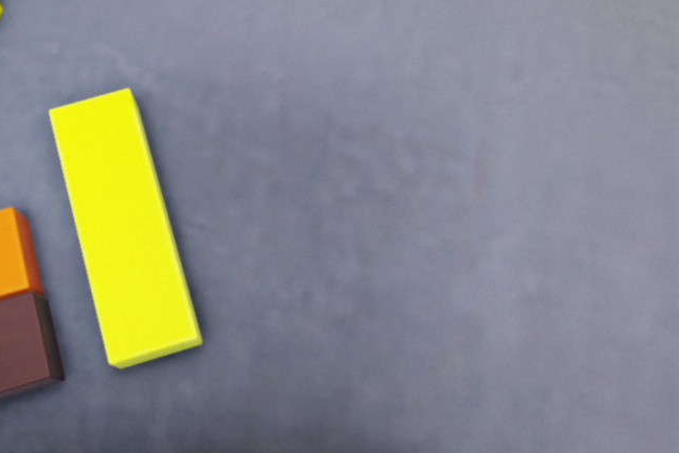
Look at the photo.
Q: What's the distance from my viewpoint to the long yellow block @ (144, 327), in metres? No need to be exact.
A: 0.20 metres
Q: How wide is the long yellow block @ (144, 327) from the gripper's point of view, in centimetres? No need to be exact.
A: 3 centimetres
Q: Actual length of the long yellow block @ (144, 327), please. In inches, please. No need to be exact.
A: 4 inches
